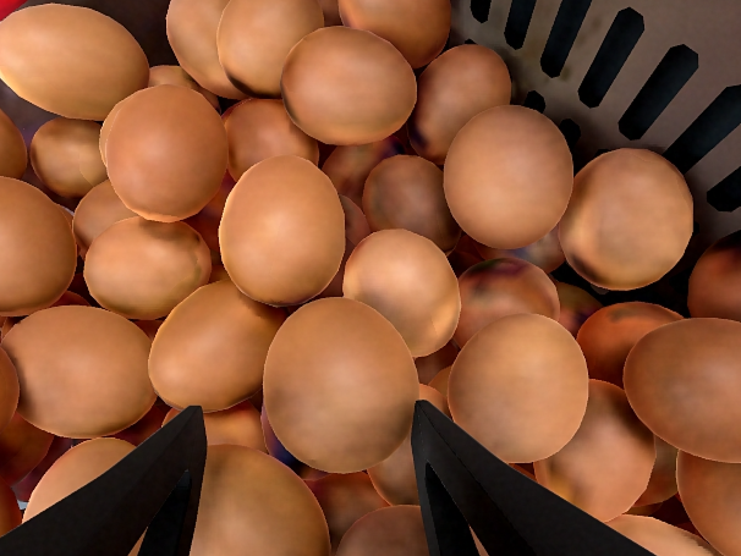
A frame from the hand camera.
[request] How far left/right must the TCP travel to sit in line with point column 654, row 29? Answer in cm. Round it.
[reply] 10 cm right
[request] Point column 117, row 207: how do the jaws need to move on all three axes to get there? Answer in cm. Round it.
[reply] 8 cm left; 2 cm up; 11 cm forward
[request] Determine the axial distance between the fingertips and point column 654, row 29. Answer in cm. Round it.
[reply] about 5 cm
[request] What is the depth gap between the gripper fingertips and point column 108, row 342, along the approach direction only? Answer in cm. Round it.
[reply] about 4 cm
